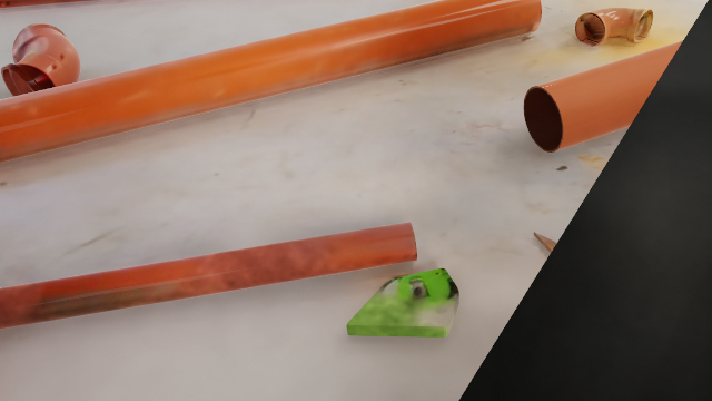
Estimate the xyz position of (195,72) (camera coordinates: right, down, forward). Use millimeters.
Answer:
(-293, -232, 1157)

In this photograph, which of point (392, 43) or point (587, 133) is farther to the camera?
point (392, 43)

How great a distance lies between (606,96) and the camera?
38.37 inches

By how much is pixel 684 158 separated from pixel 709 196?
1.43 inches

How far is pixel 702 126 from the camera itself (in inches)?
16.20

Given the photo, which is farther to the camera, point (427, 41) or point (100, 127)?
point (427, 41)

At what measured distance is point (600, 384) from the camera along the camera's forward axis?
0.904 feet

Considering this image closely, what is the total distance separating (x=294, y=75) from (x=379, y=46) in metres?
0.18

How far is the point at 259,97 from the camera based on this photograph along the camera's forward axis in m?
1.22

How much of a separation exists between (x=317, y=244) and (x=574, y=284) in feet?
1.76

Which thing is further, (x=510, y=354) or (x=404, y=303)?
(x=404, y=303)

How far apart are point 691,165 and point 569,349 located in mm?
165

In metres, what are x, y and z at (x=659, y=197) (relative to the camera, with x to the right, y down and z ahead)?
(0.174, -0.002, 0.363)

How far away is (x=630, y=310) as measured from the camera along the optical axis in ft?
1.00

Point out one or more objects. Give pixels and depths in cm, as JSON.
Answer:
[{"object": "thin reddish pipe", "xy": [27, 312], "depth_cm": 80.9}, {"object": "green wedge", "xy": [399, 311], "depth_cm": 77.0}, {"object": "long orange pipe", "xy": [188, 78], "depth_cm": 115.4}, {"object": "small pipe elbow", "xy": [629, 26], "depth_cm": 125.7}]

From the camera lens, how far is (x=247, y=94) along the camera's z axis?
1196 millimetres

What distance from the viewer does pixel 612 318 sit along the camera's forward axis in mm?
302

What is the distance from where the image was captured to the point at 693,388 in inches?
10.64
